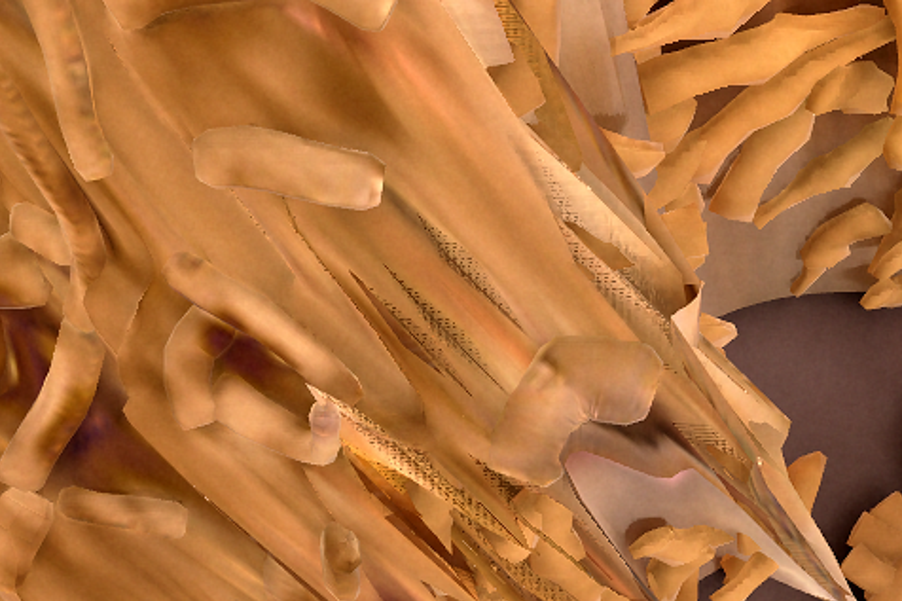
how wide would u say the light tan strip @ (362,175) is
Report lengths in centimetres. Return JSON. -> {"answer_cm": 1.2}
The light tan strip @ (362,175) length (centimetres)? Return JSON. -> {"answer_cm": 3.8}
